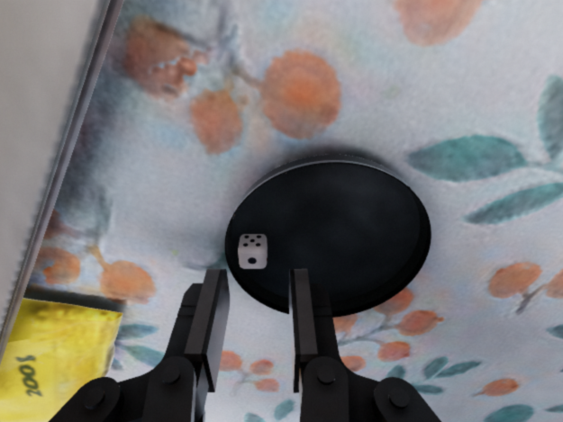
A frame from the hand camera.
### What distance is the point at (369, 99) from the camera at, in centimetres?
12.0

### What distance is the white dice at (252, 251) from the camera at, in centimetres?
14.0

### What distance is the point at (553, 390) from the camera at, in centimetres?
23.1

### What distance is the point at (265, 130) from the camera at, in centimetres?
12.7

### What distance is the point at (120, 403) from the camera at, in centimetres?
9.0

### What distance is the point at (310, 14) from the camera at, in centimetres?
10.5

